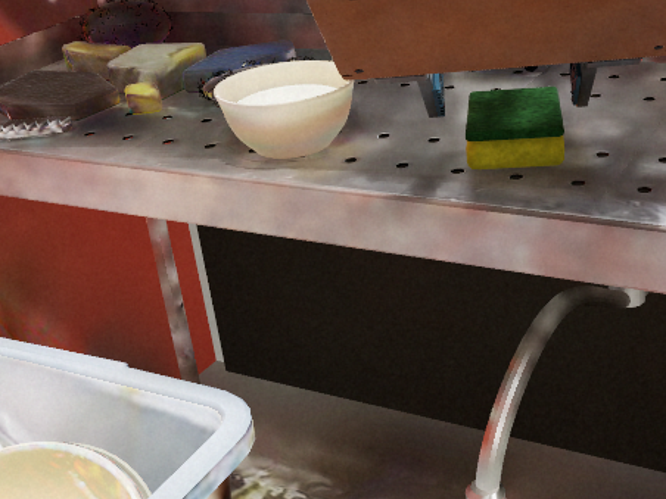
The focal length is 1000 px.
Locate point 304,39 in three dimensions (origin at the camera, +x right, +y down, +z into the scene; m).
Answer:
(-0.025, -0.182, 0.872)

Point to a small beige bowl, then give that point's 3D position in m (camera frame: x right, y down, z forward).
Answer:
[282,133], at (-0.031, -0.071, 0.612)

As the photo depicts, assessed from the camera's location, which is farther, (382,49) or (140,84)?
(140,84)

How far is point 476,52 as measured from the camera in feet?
1.491

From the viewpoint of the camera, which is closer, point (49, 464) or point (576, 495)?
point (49, 464)

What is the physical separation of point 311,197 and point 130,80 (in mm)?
268

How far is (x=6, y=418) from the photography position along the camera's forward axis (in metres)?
0.775

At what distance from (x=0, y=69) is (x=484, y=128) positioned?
495 mm

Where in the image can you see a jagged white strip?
(33, 128)

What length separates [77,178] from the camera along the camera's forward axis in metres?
0.694

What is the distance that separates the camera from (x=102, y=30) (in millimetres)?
899

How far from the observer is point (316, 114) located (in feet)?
1.999

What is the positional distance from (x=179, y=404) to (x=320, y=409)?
48.8 cm

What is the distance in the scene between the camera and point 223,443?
61.0 centimetres

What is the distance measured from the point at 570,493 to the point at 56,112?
1.931 feet

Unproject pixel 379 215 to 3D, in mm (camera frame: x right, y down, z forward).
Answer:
(27, -19, 574)

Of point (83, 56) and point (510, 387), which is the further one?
point (83, 56)

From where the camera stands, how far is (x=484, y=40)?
44.3cm

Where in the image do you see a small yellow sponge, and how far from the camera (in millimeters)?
(142, 93), 751 millimeters

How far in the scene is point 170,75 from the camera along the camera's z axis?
0.787m
